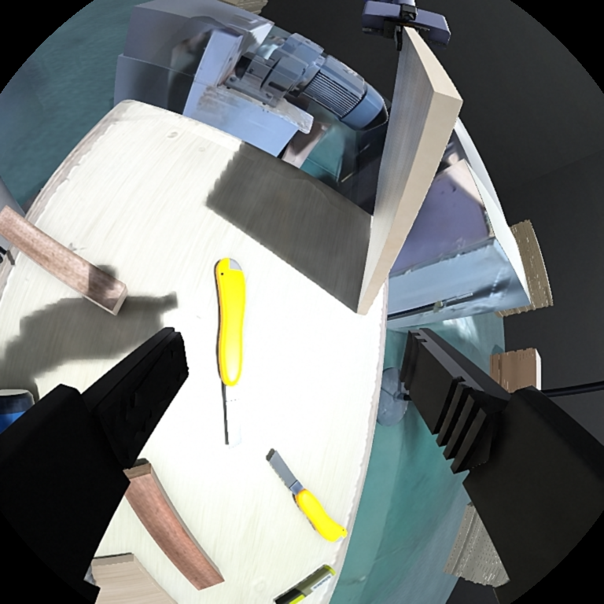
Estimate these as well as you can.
to reach the brown wooden block at (64, 268) the gripper should move how much each direction in its frame
I need it in centimeters. -> Head 23.8 cm left, 1.6 cm up and 11.9 cm forward.
With 12 cm more along my pointing direction, would I still be short of the pale square wooden board at (421, 100)? -> No
Tell me which is closer to the gripper: the point at (233, 260) or the yellow utility knife at (302, 498). -> Nearer: the point at (233, 260)
Say how far the tool tip is from the point at (233, 285). I need it in centimeters. -> Something like 23.6 cm.
